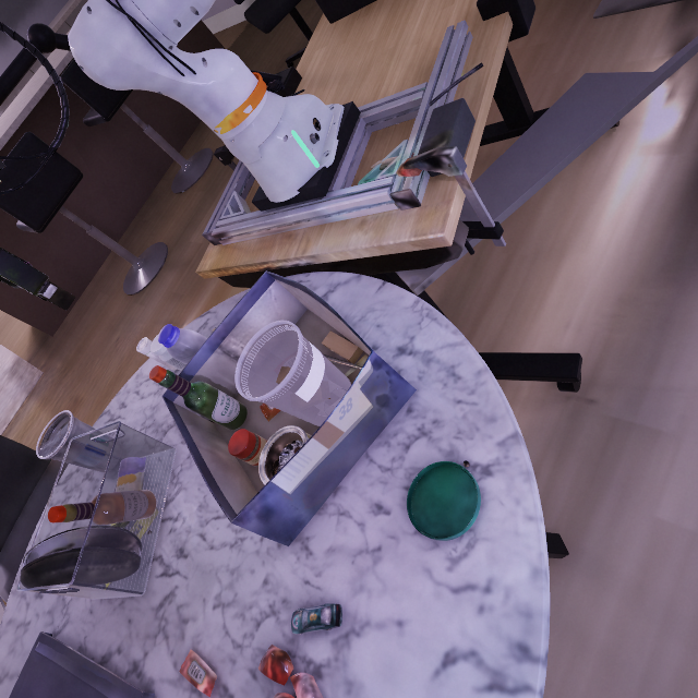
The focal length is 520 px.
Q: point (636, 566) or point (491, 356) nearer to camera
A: point (636, 566)
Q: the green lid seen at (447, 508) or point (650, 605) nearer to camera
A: the green lid seen at (447, 508)
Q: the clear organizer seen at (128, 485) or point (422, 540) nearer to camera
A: point (422, 540)
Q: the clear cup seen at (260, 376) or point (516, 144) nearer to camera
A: the clear cup seen at (260, 376)
